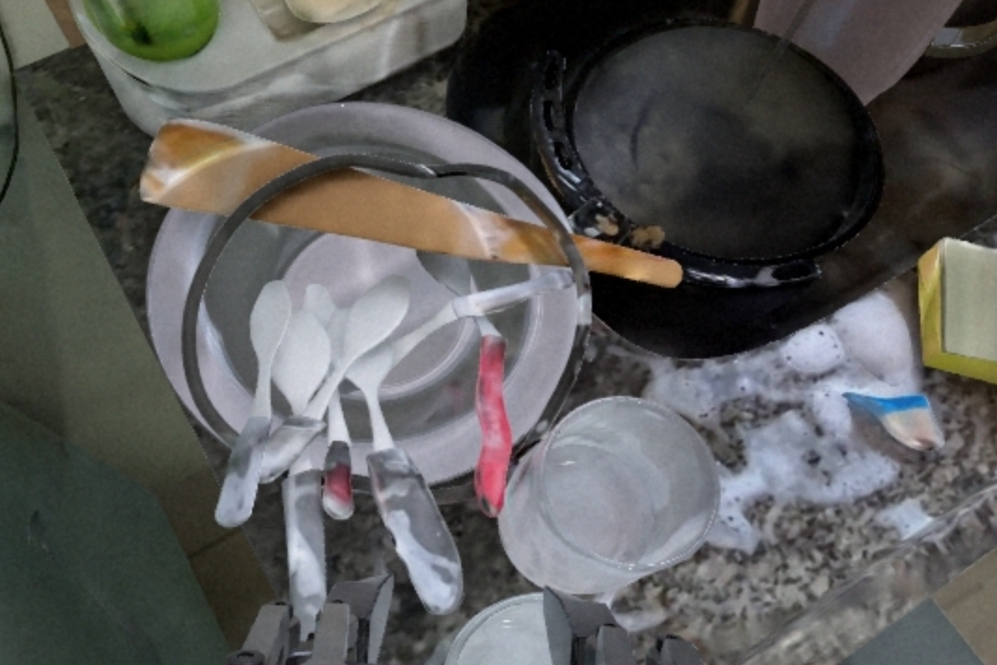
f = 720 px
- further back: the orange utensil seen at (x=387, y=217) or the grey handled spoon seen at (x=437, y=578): orange utensil
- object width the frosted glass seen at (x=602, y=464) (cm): 6.4
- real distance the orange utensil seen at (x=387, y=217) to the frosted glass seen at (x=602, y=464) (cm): 17.0
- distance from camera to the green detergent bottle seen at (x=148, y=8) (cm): 36.4
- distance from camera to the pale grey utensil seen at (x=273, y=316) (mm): 384
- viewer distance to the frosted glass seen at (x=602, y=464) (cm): 34.4
